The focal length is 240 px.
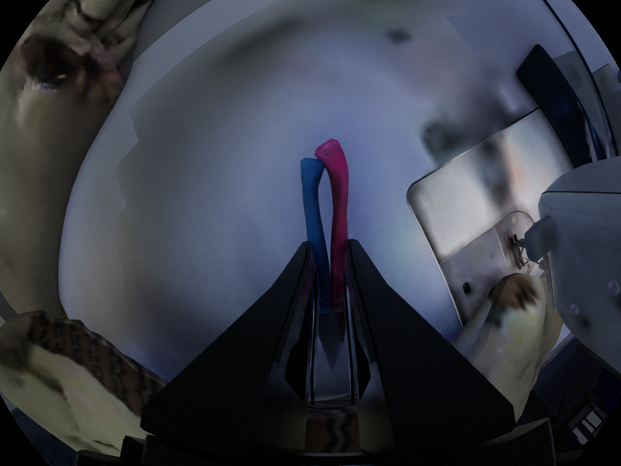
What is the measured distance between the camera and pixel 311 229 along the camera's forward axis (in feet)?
0.31

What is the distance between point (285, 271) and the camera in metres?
0.07

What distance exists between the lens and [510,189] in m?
0.14

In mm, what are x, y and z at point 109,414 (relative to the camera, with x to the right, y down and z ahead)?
(-130, 117, 84)

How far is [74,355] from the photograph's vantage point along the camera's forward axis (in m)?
0.08

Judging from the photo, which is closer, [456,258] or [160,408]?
[160,408]

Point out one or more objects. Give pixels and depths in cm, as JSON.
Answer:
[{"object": "dark mobile phone", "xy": [538, 90], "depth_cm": 11.5}, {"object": "sewing machine component", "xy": [541, 244], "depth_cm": 7.3}]

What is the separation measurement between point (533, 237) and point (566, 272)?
27mm

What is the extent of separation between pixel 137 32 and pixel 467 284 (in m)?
0.39

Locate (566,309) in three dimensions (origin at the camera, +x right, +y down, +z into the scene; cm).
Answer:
(13.1, 3.9, 6.8)

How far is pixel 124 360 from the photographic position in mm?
88

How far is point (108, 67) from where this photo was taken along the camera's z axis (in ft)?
0.42

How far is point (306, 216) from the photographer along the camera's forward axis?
0.09 meters

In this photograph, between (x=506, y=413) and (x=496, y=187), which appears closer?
(x=506, y=413)

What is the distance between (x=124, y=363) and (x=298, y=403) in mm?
101

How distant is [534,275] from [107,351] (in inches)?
12.34

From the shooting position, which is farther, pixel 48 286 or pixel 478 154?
pixel 48 286

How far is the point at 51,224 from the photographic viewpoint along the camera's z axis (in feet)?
0.55
